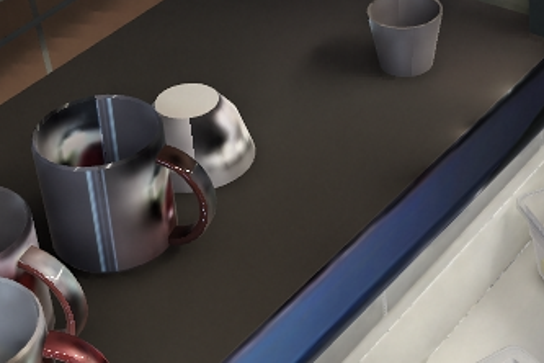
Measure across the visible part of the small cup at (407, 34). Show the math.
Physical span ~ 4.7 cm
Edges: (372, 34), (437, 34)
Apparent span = 437 - 372 = 65 px
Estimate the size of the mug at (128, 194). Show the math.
Physical span ~ 11.1 cm
Edges: (106, 95), (144, 264)
Apparent span = sqrt((144 - 106)**2 + (264 - 95)**2) = 173 px
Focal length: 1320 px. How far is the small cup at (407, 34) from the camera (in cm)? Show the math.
Distance from the camera = focal length * physical span / apparent span = 1320 * 4.7 / 65 = 95.4 cm
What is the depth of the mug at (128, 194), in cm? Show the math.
Distance from the camera = focal length * physical span / apparent span = 1320 * 11.1 / 173 = 84.7 cm
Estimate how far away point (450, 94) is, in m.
0.96
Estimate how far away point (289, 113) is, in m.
0.96
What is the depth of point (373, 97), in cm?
96.9
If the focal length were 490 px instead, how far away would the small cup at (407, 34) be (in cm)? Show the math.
Distance from the camera = focal length * physical span / apparent span = 490 * 4.7 / 65 = 35.4 cm
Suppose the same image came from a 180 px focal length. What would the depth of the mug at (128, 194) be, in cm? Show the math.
Distance from the camera = focal length * physical span / apparent span = 180 * 11.1 / 173 = 11.5 cm
